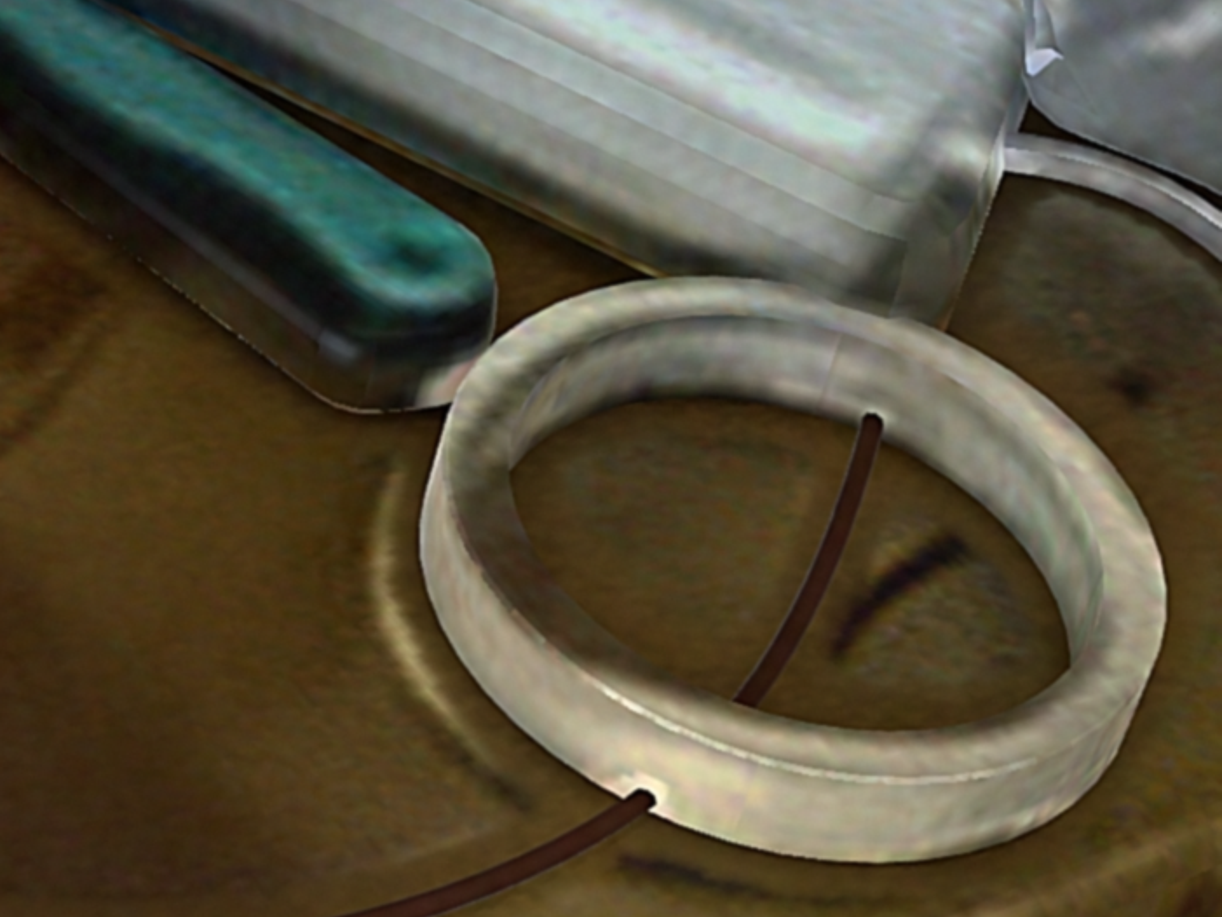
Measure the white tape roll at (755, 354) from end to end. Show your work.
Real size: about 8.8 cm
Edges: (434, 467), (1148, 675)
Size in pixels = sqrt((1148 - 434)^2 + (675 - 467)^2) = 744 px
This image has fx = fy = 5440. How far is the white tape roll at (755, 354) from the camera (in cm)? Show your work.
Distance from the camera = focal length * real size / size in pixels = 5440 * 8.8 / 744 = 64.3 cm
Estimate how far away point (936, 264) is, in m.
0.683
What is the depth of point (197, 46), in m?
0.713
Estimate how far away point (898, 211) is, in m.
0.682
